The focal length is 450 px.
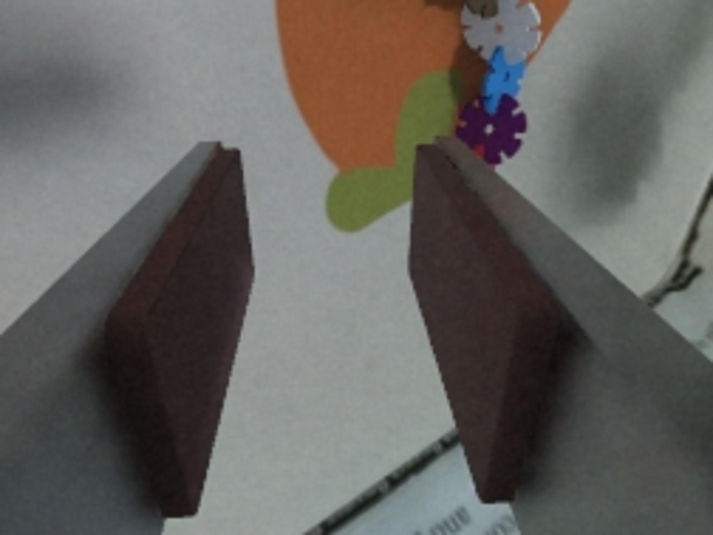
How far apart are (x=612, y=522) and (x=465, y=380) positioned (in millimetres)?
20

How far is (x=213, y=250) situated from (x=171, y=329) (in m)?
0.015

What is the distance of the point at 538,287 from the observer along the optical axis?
0.036 metres

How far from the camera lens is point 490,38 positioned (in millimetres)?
177

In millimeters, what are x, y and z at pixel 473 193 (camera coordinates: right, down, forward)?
(13, -9, 51)

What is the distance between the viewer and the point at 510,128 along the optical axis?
0.192 meters

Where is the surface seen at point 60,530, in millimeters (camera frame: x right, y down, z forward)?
(-17, 15, 28)

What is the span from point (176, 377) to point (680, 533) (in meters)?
0.034

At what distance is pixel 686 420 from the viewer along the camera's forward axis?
2.5 centimetres

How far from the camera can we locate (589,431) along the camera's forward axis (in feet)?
0.103

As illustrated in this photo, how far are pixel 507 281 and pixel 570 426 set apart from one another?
1.1 centimetres

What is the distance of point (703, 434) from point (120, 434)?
0.037 meters

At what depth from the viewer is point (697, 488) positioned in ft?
0.074

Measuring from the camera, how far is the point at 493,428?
0.134ft

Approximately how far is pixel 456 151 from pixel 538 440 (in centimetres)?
3.8

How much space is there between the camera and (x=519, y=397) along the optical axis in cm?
3.8

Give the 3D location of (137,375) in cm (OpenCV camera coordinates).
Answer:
(-1.6, 0.7, 3.4)

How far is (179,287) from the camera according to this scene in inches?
1.54
